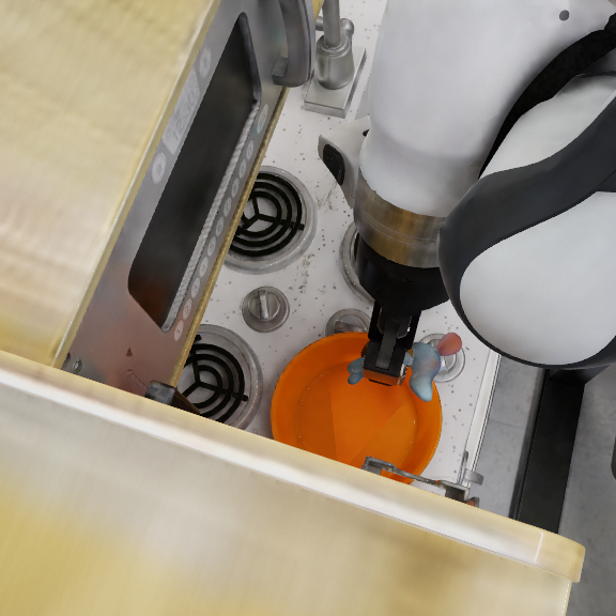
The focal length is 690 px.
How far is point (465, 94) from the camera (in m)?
0.326
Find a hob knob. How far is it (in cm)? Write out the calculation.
Position in the image: (265, 305)
Opposite edges: (252, 294), (275, 317)
Span in the image = sqrt((275 - 252)**2 + (317 - 294)**2) = 33 px
Real span ~ 3.7 cm
Depth = focal length * real span / span in the image = 690 * 3.7 / 33 = 77.4 cm
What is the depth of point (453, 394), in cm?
69.8
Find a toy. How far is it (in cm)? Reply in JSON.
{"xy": [419, 356], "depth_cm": 57.6}
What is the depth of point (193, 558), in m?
0.254
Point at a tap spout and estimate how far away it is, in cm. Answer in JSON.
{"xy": [329, 31], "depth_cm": 74.2}
